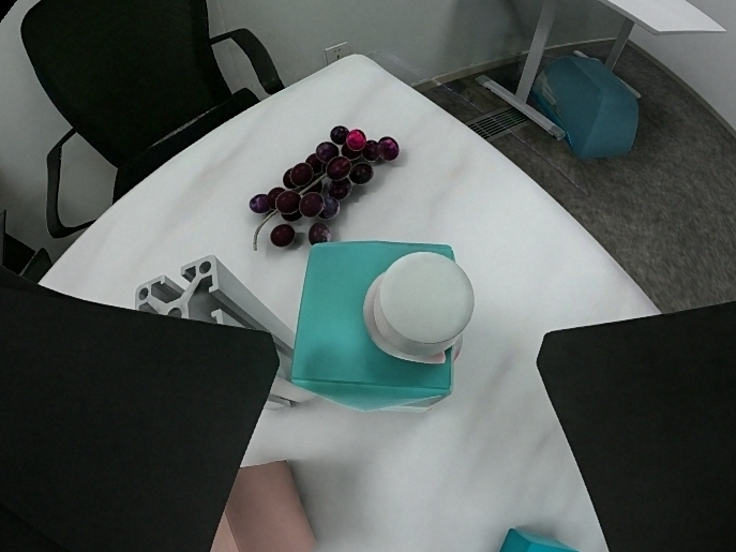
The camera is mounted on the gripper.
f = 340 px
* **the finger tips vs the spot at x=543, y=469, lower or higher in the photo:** Higher.
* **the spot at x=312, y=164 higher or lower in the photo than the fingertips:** Higher.
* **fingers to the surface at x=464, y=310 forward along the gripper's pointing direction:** 0.8 centimeters.
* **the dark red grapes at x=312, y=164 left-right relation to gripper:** Left.
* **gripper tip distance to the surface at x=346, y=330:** 2.5 centimeters.
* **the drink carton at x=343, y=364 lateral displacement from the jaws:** Left by 2.0 centimeters.
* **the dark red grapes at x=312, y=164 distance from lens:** 26.7 centimeters.
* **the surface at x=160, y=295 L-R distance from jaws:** Left by 9.6 centimeters.
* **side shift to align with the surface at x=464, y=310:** Right by 1.5 centimeters.
